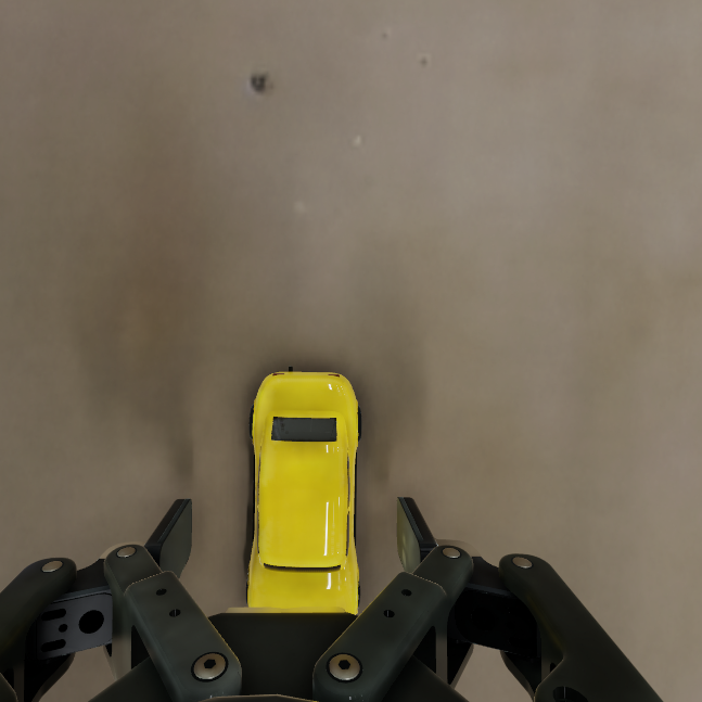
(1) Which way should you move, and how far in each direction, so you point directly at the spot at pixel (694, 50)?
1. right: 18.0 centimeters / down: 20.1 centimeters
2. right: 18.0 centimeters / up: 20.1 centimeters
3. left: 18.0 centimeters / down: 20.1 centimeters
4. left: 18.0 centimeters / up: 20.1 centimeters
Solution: 2
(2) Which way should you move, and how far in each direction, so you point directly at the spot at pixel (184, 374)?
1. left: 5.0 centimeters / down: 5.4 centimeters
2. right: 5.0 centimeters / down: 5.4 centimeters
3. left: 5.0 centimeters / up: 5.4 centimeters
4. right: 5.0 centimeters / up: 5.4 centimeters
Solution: 3
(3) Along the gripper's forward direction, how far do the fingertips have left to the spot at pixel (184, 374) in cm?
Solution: 1.4 centimeters
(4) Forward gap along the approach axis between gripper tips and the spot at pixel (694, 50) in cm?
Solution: 1.1 centimeters
